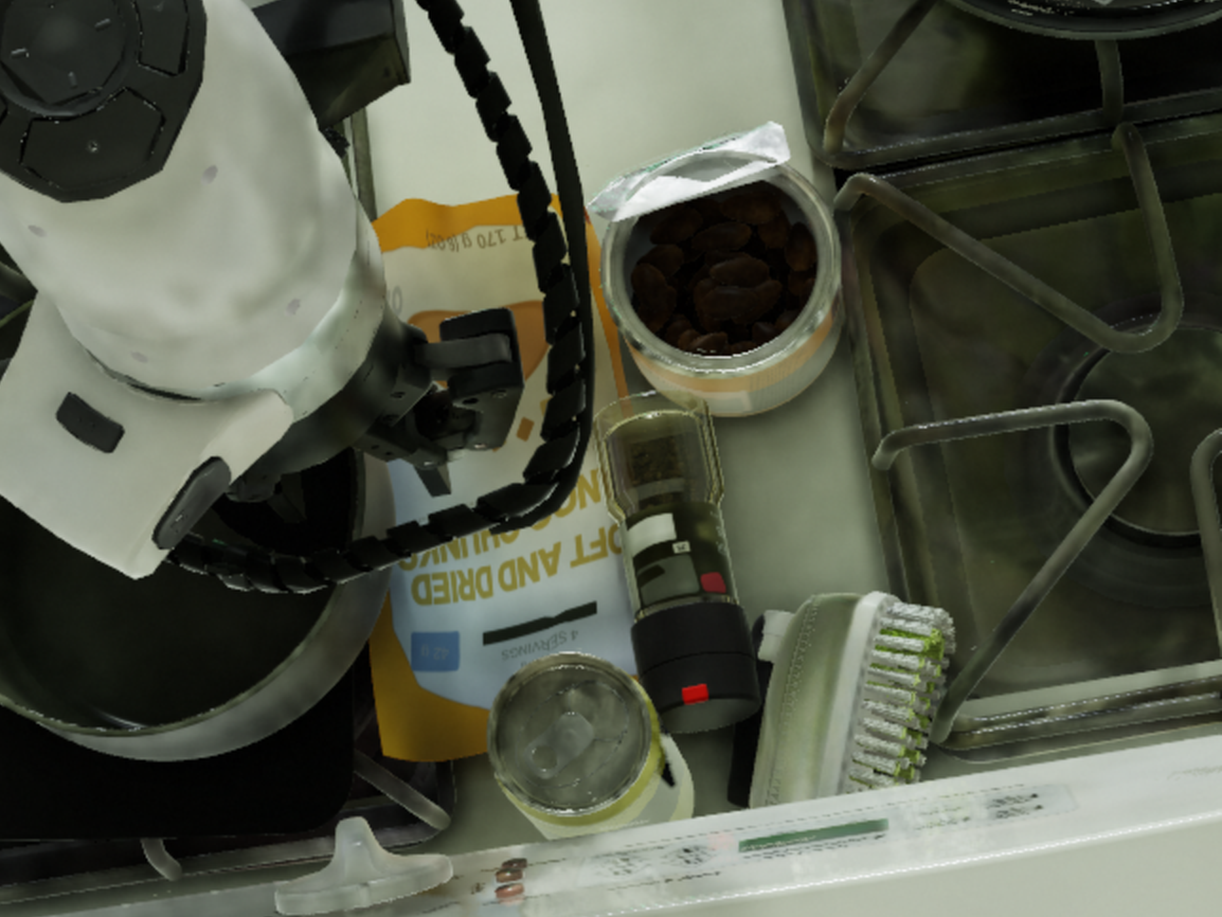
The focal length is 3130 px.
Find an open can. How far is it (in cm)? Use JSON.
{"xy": [713, 377], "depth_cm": 110.7}
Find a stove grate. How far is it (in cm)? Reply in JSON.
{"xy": [997, 266], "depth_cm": 112.0}
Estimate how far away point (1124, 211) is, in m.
1.171
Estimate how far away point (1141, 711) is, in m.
1.109
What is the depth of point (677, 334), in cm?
115.4
